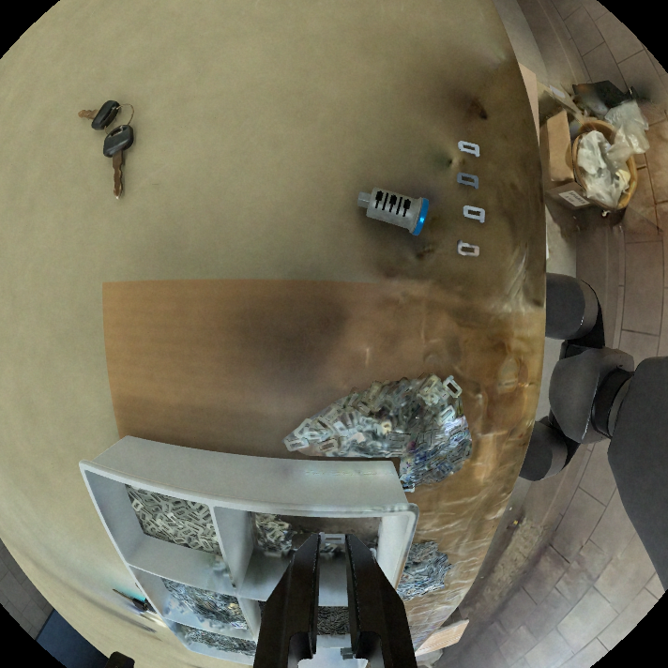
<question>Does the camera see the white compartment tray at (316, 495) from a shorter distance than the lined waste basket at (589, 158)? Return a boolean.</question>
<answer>True</answer>
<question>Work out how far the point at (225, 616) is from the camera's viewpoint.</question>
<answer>The point at (225, 616) sits about 127 millimeters away.</answer>
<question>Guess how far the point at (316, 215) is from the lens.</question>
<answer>About 122 millimeters.</answer>
